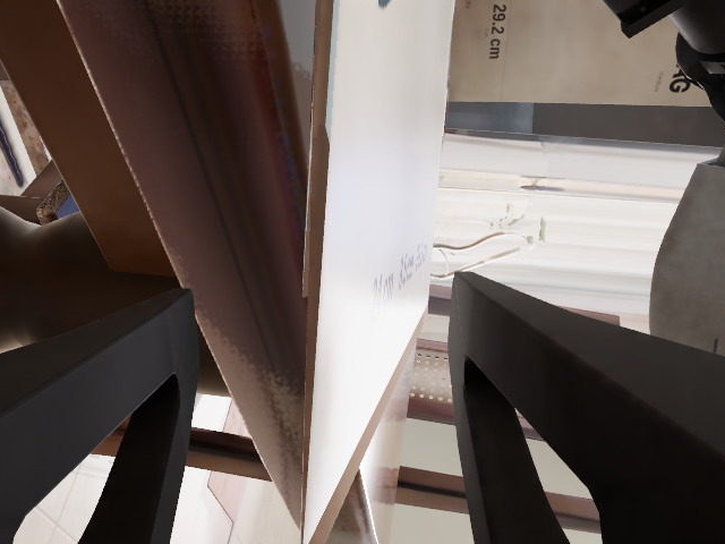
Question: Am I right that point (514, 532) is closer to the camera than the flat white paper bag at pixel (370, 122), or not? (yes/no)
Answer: Yes.

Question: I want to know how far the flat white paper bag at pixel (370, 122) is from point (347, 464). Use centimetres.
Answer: 6.1

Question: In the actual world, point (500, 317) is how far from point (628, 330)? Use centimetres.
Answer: 1.5

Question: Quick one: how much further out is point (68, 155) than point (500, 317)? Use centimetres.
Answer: 19.8

